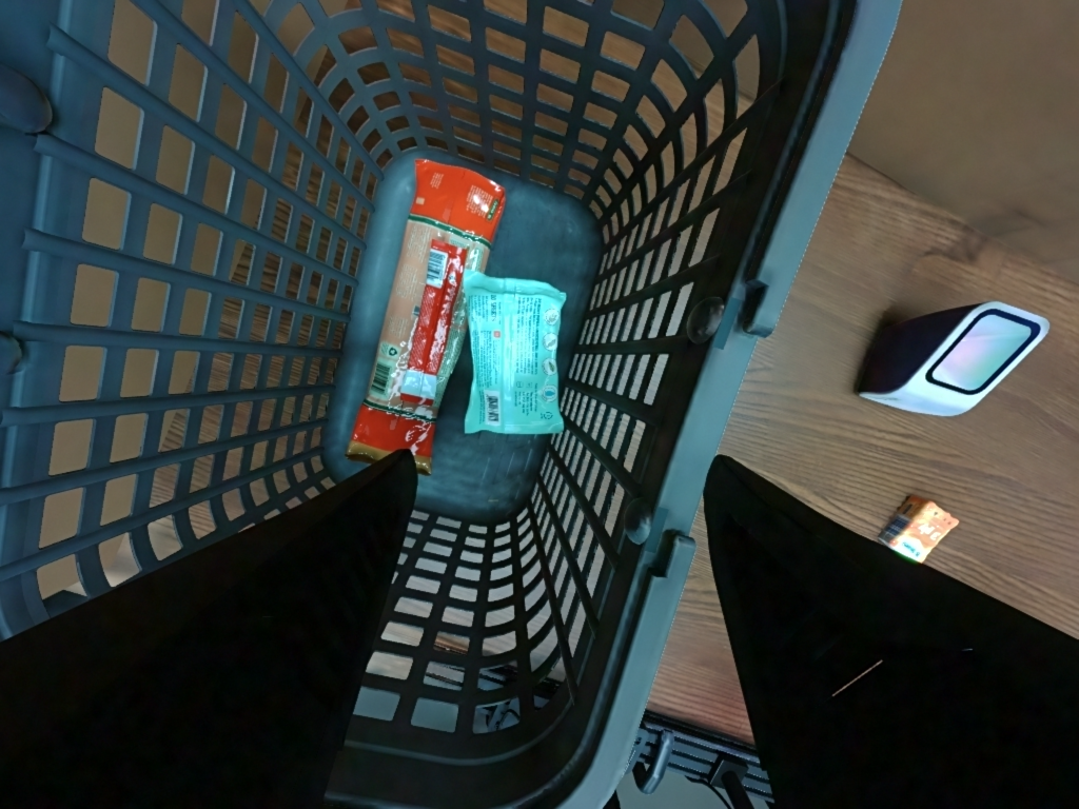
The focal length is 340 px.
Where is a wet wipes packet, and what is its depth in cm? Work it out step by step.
Pixel: (522, 324)
Edge pixels: (512, 432), (514, 278)
Apparent size = √((514 − 512)² + (432 − 278)²) = 154 px
Real size ≈ 12.2 cm
Distance from the camera = focal length × real size / apparent size = 340 × 12.2 / 154 = 26.9 cm
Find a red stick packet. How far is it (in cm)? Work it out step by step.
Pixel: (435, 312)
Edge pixels: (417, 403), (450, 244)
Apparent size = √((450 − 417)² + (403 − 244)²) = 162 px
Real size ≈ 15.2 cm
Distance from the camera = focal length × real size / apparent size = 340 × 15.2 / 162 = 31.9 cm
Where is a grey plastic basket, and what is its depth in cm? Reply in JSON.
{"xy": [792, 119], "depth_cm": 12.6}
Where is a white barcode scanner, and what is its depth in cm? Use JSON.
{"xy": [970, 336], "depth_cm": 37.2}
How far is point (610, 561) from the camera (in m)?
0.164
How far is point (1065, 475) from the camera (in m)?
0.464
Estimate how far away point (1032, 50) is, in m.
0.256
